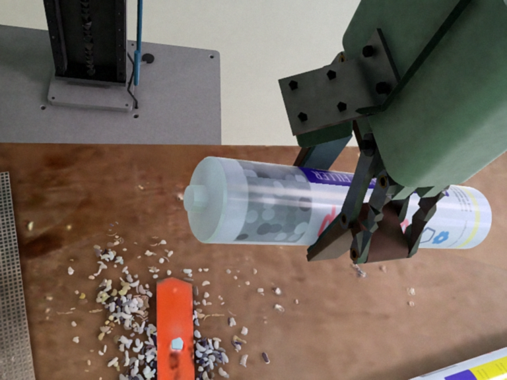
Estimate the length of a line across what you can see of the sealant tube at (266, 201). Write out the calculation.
Actual size ≈ 4.5 cm
Opposite edges: (261, 244), (271, 163)
Size in pixels = √((271 - 261)² + (244 - 163)²) = 82 px
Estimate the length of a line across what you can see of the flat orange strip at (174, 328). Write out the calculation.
Actual size ≈ 3.3 cm
Opposite edges: (157, 328), (193, 328)
Size in pixels = 193 - 157 = 36 px
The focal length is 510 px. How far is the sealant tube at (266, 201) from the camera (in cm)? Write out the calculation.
Distance from the camera = focal length · actual size / size in pixels = 510 · 4.5 / 82 = 28.0 cm
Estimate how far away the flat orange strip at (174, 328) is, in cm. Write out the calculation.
Distance from the camera = focal length · actual size / size in pixels = 510 · 3.3 / 36 = 46.8 cm
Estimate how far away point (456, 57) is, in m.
0.161
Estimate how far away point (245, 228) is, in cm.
26.9
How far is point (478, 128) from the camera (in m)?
0.167
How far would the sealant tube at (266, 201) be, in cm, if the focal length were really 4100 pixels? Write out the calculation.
Distance from the camera = focal length · actual size / size in pixels = 4100 · 4.5 / 82 = 225.0 cm
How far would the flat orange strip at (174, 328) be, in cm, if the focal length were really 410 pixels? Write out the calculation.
Distance from the camera = focal length · actual size / size in pixels = 410 · 3.3 / 36 = 37.6 cm
